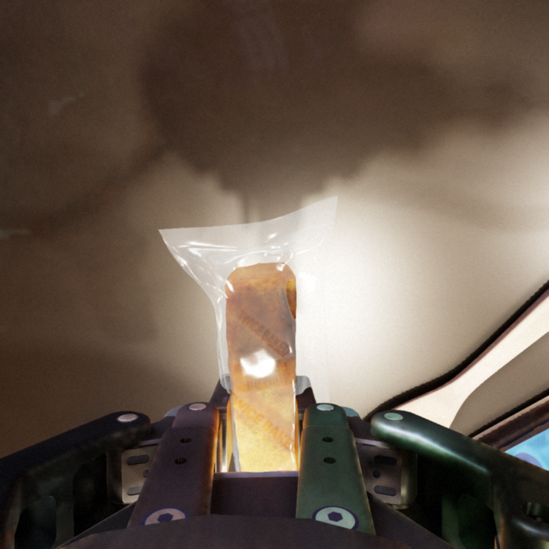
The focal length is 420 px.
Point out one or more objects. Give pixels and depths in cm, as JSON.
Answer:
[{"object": "wooden spoon", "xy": [438, 406], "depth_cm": 28.0}]

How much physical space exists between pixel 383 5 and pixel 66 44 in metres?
0.17

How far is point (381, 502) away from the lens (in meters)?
0.08

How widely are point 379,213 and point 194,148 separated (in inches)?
4.50

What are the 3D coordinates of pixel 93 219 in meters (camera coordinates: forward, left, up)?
(0.262, 0.113, 0.035)

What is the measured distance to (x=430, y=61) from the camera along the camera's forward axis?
22.0cm

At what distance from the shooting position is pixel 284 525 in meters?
0.03

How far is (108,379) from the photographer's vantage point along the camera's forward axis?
0.30 m

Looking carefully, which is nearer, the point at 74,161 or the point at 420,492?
the point at 420,492

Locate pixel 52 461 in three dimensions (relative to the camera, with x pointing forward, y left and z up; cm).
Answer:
(9.0, 4.8, -4.0)

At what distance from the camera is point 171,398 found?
0.992ft

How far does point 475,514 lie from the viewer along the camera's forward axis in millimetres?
94

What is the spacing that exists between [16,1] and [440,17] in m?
0.22

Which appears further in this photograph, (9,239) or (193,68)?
(9,239)

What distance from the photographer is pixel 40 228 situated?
0.27m

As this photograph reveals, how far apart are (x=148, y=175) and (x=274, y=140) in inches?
3.07

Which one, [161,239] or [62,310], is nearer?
[161,239]

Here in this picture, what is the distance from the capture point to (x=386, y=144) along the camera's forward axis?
23.5cm
